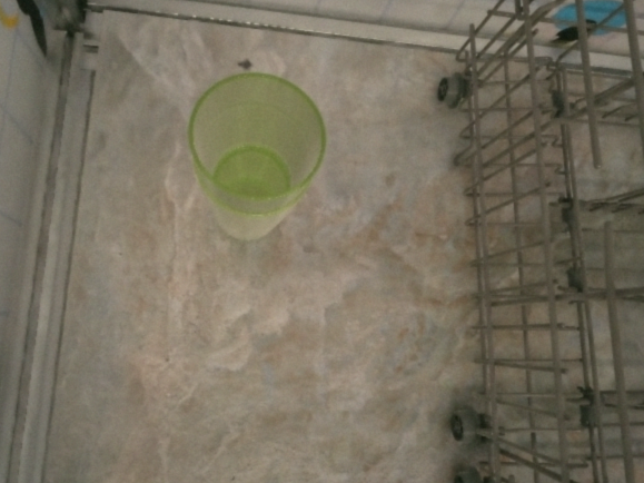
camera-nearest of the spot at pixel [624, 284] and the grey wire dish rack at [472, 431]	the grey wire dish rack at [472, 431]
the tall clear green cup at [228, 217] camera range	13.9 inches
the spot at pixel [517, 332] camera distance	19.6 inches
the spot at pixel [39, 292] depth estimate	18.7 inches
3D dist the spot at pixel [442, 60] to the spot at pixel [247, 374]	15.3 inches
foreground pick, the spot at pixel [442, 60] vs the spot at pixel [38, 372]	the spot at pixel [38, 372]
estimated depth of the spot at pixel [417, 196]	19.9 inches
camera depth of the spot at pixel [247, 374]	17.4 inches
